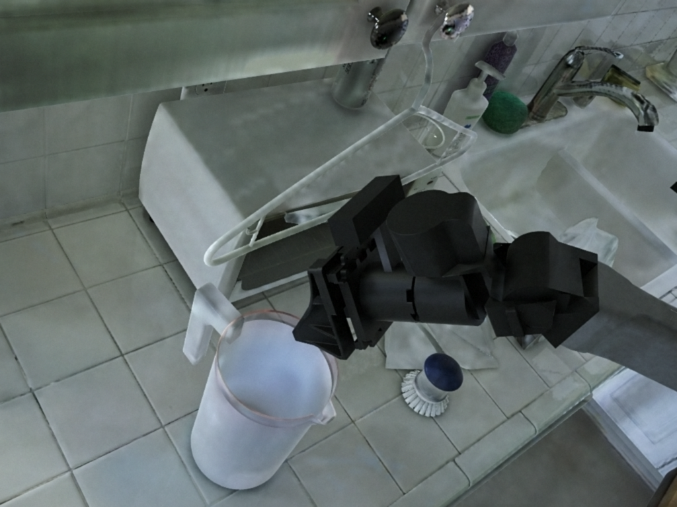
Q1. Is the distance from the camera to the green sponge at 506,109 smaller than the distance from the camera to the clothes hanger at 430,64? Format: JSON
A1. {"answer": false}

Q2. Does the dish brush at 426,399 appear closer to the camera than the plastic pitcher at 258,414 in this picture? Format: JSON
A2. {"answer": false}

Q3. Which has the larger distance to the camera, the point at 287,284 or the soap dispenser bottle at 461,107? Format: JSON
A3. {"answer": "soap dispenser bottle at 461,107"}

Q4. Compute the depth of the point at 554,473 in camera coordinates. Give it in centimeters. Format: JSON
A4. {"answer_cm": 204.9}

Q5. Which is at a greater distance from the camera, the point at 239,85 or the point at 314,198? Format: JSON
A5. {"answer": "point at 239,85"}

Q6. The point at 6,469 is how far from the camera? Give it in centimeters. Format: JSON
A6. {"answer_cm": 69.6}

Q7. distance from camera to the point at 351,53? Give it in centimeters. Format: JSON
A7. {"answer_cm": 53.4}

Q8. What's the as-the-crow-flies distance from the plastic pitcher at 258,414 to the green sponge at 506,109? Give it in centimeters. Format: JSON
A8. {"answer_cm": 105.0}

